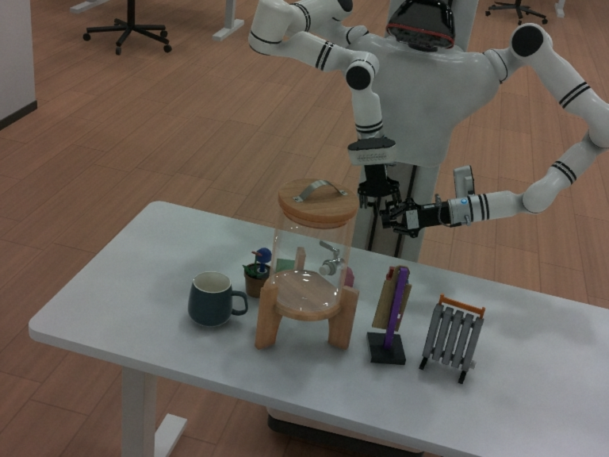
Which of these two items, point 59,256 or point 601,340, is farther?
point 59,256

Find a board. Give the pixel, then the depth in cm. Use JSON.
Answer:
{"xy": [388, 286], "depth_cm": 147.0}

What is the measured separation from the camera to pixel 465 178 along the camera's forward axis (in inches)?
66.03

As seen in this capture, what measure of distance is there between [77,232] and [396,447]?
1690mm

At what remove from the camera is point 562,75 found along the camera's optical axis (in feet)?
5.338

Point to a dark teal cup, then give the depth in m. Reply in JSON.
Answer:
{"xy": [204, 298], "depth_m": 1.499}

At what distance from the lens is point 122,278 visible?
1.649 metres

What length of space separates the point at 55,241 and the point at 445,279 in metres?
1.877

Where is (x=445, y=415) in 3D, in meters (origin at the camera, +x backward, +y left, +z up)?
(-1.398, -0.261, -0.346)

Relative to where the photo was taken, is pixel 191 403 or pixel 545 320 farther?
pixel 191 403

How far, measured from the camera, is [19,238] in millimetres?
3090

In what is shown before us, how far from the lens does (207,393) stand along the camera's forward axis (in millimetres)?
2438

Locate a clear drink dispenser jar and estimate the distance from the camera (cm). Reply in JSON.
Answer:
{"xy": [308, 289], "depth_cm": 142.1}

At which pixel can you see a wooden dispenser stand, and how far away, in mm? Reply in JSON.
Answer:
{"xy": [343, 309], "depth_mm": 1486}

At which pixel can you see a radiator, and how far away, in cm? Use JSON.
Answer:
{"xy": [465, 329], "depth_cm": 144.9}

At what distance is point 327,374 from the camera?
1.457 m

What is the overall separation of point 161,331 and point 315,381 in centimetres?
32.8

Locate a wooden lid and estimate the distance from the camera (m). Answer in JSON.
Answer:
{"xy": [324, 209], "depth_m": 1.360}

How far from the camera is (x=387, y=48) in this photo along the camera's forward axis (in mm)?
1697

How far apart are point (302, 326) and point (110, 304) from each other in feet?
1.316

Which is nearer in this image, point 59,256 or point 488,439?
point 488,439

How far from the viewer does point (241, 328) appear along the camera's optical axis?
155.0cm

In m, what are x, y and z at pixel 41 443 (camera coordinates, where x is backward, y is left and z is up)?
(-2.175, 0.757, -0.618)
